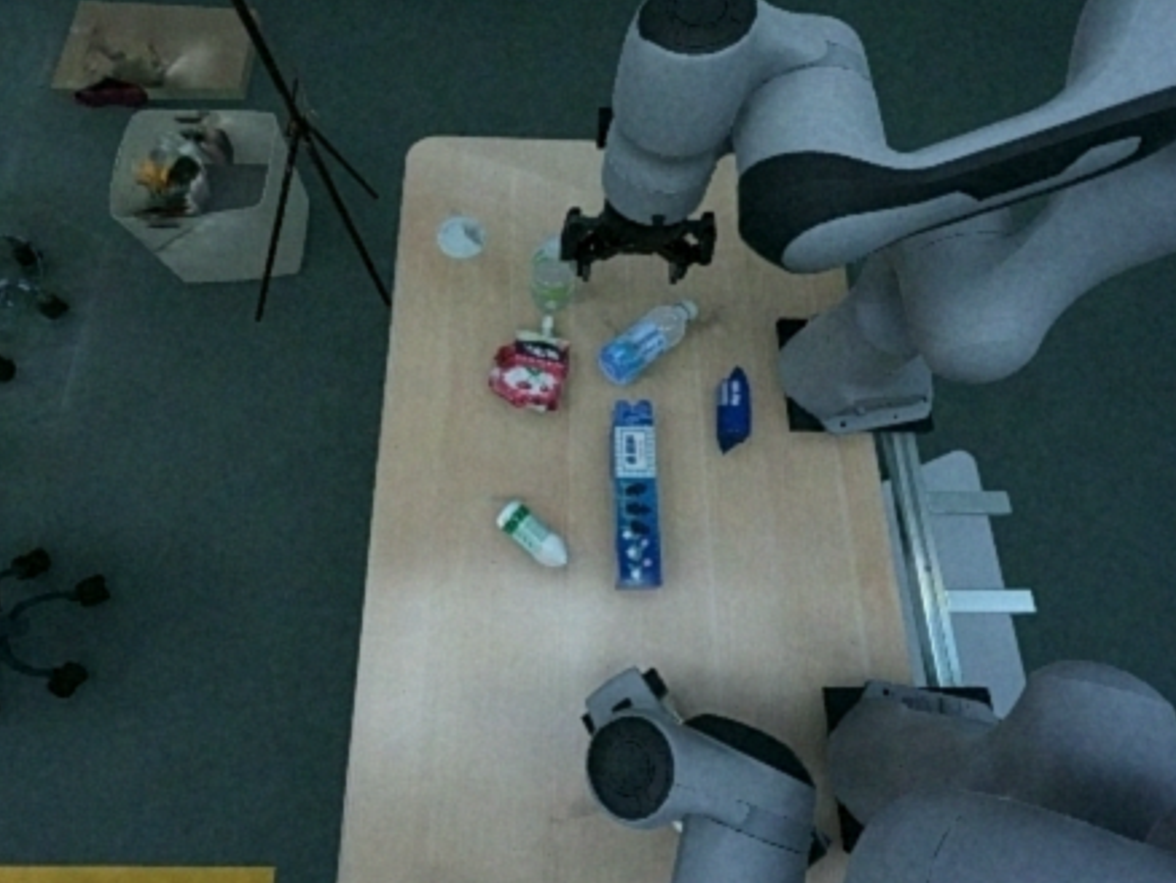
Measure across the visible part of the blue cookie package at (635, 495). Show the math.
True size ≈ 23.6 cm
Opposite edges: (634, 405), (637, 590)
Size in the image = √((637 - 634)² + (590 - 405)²) = 185 px
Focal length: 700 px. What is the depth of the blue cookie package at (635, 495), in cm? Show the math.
Depth = focal length · true size / size in the image = 700 · 23.6 / 185 = 89.3 cm
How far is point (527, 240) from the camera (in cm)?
110.0
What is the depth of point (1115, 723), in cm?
51.4
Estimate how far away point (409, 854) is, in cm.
78.8
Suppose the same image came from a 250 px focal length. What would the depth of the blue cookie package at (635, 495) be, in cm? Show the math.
Depth = focal length · true size / size in the image = 250 · 23.6 / 185 = 31.9 cm
